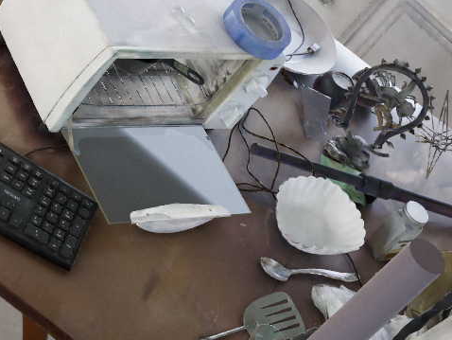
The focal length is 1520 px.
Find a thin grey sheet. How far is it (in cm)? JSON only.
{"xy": [316, 119], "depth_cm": 258.5}
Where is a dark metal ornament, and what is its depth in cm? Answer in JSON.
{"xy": [393, 98], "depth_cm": 249.1}
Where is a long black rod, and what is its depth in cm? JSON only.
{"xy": [391, 192], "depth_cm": 252.9}
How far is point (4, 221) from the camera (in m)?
2.07
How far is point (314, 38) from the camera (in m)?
2.76
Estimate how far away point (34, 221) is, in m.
2.10
